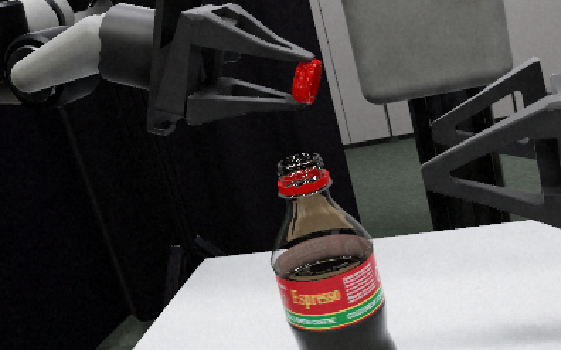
Determine the distance from the red bottle cap at pixel 303,74 to the surface at 291,286. Tell me briefly.
I get 140 millimetres.
Is the surface at 463,206 more in the foreground than the red bottle cap at pixel 303,74? Reply YES or NO.
NO.
Which sits in front relative to the camera, the surface at 152,268 or the surface at 291,286? Tell me briefly.
I'd say the surface at 291,286.
Determine whether the surface at 281,146 is located at a distance greater than 3000 millimetres from the camera. Reply YES or NO.
NO.
Can you tell if the surface at 142,347 is closer to the camera than the surface at 257,138? Reply YES or NO.
YES.
